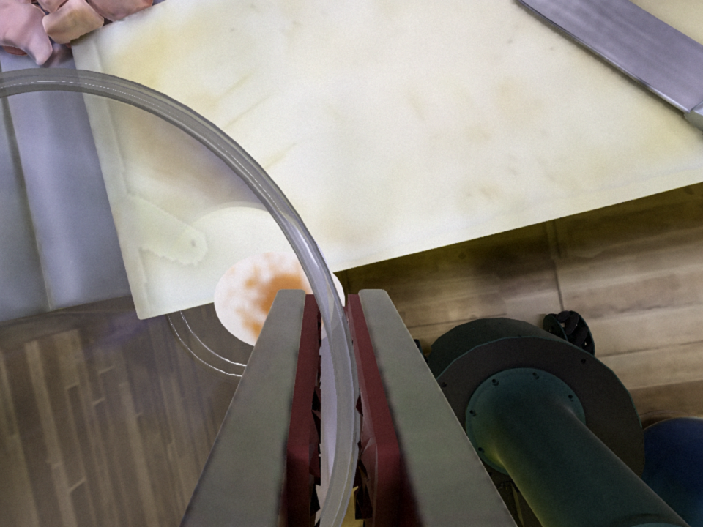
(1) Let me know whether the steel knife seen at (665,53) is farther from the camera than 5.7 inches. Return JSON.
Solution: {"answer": true}
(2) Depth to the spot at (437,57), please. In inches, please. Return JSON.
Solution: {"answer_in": 11.3}
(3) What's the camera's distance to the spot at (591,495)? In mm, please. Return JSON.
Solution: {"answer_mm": 509}
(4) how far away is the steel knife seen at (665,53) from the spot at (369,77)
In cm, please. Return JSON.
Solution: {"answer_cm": 20.5}
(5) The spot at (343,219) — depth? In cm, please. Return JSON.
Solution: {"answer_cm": 29.9}
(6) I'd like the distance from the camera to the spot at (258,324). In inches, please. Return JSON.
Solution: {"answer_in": 4.9}
